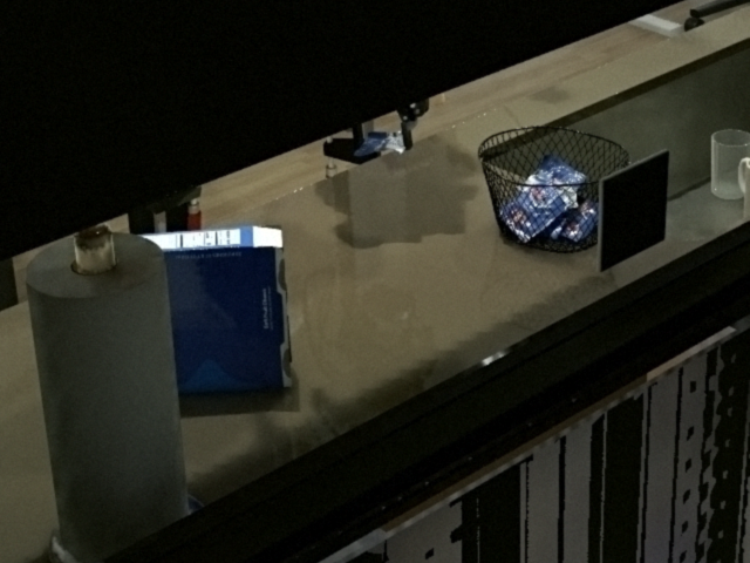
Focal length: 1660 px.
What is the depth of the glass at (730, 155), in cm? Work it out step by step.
Actual span ≈ 11.4 cm
Endpoints: (730, 130), (730, 199)
Apparent span = 199 - 130 = 69 px
Distance from the camera = focal length * actual span / apparent span = 1660 * 11.4 / 69 = 274.3 cm
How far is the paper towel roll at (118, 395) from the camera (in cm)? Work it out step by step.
Actual span ≈ 12.5 cm
Endpoints: (42, 406), (177, 388)
Apparent span = sqrt((177 - 42)^2 + (406 - 388)^2) = 136 px
Distance from the camera = focal length * actual span / apparent span = 1660 * 12.5 / 136 = 152.6 cm
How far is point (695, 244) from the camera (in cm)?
213.0
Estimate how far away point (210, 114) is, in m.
1.337
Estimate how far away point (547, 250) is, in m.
2.125
